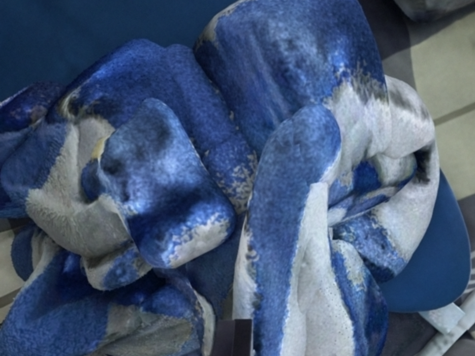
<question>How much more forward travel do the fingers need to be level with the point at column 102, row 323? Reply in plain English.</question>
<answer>Approx. 115mm.</answer>
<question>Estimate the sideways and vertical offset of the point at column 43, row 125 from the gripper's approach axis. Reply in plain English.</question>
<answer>Aligning the claw with the point at column 43, row 125 in the tool frame takes 136mm left and 70mm up.</answer>
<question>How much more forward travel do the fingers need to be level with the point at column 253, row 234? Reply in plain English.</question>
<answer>Approx. 77mm.</answer>
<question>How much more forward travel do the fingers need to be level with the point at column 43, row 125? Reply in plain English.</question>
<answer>Approx. 136mm.</answer>
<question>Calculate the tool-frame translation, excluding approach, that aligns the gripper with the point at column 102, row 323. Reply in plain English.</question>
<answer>It's 103mm left and 67mm down in the gripper's frame.</answer>
